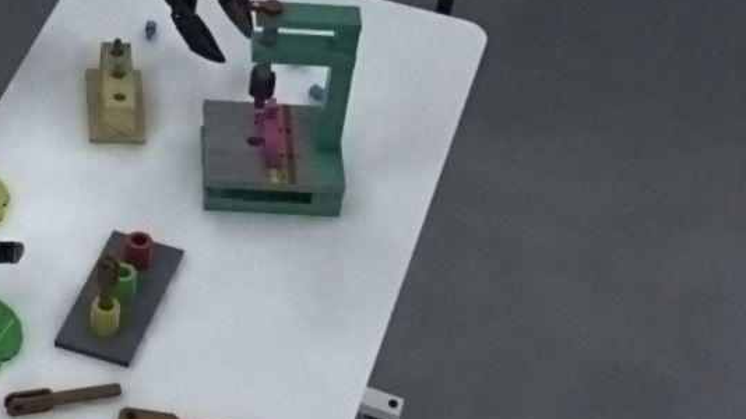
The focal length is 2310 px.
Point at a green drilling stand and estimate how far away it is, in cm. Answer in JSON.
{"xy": [242, 192], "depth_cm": 304.6}
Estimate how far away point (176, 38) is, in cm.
329.1
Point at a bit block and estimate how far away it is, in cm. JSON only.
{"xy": [105, 126], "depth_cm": 309.4}
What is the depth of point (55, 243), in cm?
295.8
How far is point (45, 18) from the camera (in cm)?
458.2
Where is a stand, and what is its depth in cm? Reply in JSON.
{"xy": [84, 324], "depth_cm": 284.3}
